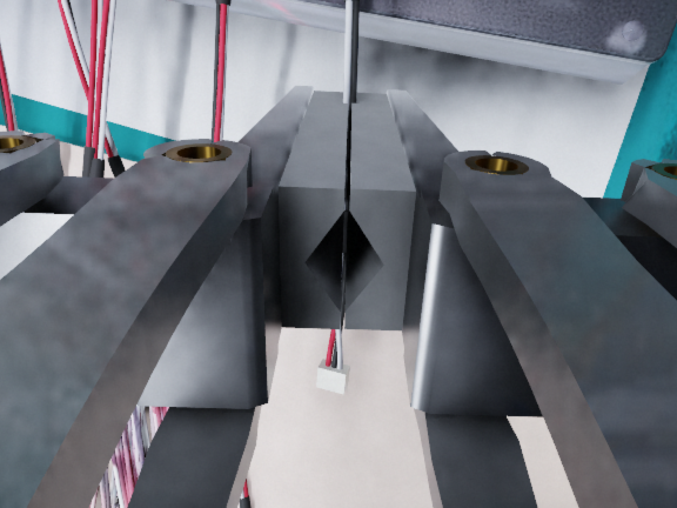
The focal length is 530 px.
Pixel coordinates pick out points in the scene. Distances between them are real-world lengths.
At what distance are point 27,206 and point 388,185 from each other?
0.036 meters

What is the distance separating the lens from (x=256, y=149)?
70 millimetres

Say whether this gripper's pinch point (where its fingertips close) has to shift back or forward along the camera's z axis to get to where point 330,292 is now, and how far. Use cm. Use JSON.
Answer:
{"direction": "back", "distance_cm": 4.9}

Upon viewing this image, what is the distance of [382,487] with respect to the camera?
148mm

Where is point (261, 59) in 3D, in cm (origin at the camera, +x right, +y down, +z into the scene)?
(-2.1, -5.2, 14.4)

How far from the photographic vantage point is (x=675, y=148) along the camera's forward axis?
118 mm

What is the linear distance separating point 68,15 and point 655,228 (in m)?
0.133

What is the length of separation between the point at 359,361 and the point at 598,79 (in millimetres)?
91

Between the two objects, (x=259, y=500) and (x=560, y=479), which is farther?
(x=259, y=500)

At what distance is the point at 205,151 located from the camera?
0.171 ft

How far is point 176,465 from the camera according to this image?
0.170ft

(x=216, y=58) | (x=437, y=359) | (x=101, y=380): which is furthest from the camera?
(x=216, y=58)

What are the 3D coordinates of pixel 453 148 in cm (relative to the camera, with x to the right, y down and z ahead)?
(1.6, -1.5, 7.4)

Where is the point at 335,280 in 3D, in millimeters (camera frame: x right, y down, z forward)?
(0, 4, 72)

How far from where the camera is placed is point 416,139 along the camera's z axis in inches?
3.06

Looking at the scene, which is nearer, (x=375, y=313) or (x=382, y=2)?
(x=375, y=313)

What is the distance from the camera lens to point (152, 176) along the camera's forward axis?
0.044m

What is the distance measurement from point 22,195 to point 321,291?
1.31 inches

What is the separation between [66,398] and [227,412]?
3.9 centimetres

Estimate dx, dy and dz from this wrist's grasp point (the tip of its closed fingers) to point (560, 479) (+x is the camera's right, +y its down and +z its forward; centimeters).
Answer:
(5.4, 8.2, 1.6)

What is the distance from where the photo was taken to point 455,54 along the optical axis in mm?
129

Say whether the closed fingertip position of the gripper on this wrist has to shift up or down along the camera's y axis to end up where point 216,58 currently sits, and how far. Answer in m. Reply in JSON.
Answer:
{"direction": "up", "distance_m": 0.017}

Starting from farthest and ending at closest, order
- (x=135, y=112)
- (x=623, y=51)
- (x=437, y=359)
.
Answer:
(x=135, y=112) → (x=623, y=51) → (x=437, y=359)

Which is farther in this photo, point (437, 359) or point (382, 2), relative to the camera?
point (382, 2)

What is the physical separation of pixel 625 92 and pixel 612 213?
83 mm

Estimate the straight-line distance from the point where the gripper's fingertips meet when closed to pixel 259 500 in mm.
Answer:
111

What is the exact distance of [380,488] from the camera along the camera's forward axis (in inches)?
5.83
